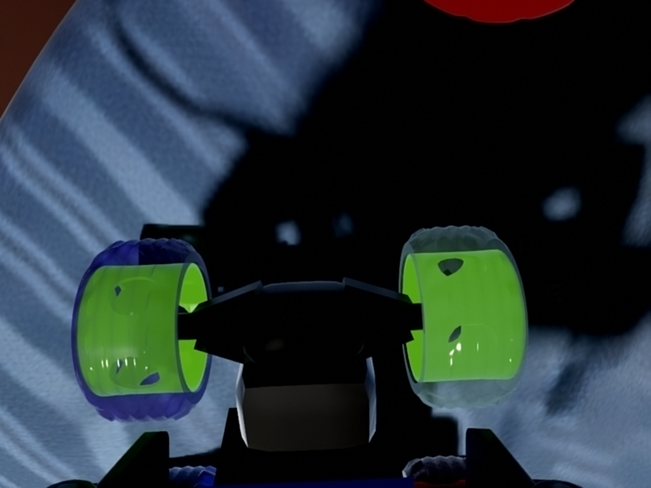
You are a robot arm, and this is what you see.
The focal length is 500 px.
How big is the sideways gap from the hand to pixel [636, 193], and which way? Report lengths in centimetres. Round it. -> right: 13
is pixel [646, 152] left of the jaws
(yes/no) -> no
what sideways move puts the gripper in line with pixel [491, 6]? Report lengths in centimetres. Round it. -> right: 6
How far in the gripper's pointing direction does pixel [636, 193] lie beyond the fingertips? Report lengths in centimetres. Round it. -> 4
